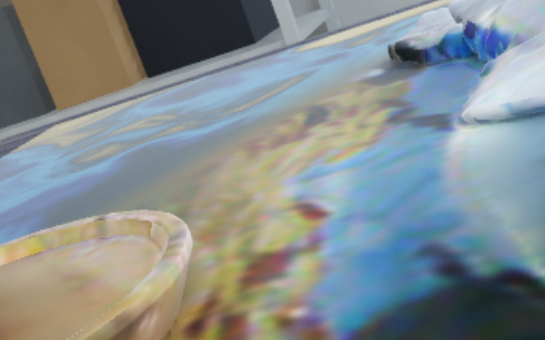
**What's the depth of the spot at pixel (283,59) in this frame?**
Approximately 70 centimeters

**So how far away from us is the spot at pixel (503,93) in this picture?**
Approximately 33 centimeters

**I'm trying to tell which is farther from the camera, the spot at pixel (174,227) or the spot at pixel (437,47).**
The spot at pixel (437,47)

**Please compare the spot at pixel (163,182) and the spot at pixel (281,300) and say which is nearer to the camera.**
The spot at pixel (281,300)

